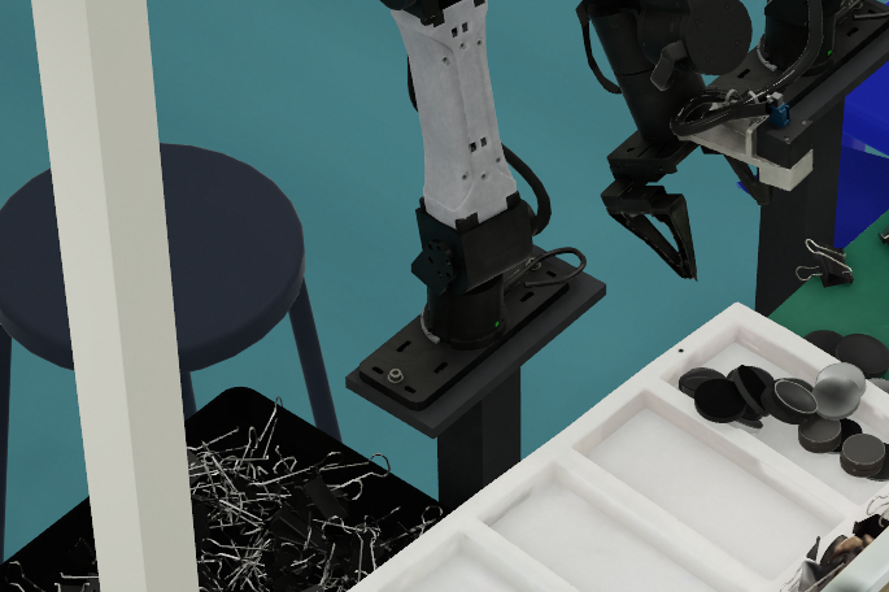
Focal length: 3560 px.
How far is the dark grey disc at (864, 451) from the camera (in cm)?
279.7
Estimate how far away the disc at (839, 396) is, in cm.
276.9
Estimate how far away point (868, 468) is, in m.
2.801
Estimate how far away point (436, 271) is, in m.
2.849
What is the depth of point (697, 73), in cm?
245.1
